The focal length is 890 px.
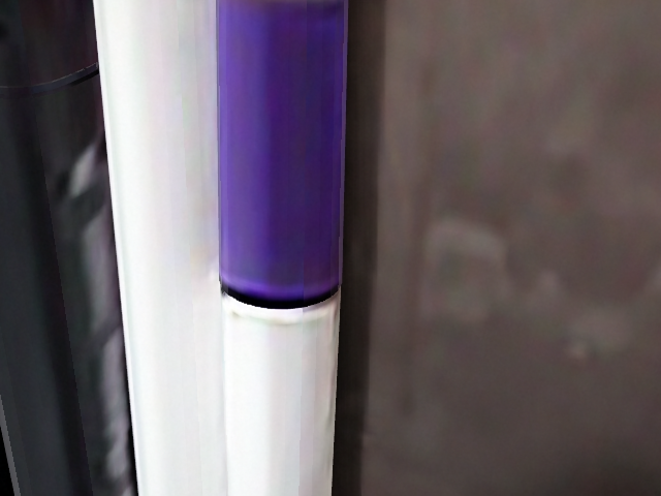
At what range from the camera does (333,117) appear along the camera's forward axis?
0.08m

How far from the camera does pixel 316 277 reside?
8.8 centimetres

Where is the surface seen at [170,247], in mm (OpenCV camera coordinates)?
(-16, 0, 91)

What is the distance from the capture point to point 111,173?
9.1cm

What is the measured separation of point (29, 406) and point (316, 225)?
1.76 inches

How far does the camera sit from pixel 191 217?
0.296 feet

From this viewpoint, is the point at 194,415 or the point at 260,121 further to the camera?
the point at 194,415

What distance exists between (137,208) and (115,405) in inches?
1.23

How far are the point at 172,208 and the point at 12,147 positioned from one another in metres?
0.02

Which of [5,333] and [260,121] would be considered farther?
[5,333]

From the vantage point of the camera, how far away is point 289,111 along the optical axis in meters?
0.08

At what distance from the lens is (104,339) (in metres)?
0.10

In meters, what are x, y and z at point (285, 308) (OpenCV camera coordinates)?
(-0.004, 0.006, 0.088)

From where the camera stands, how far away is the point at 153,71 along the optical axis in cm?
8.3

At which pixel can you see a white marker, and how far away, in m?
(280, 405), 0.094 m

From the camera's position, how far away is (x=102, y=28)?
3.26 inches
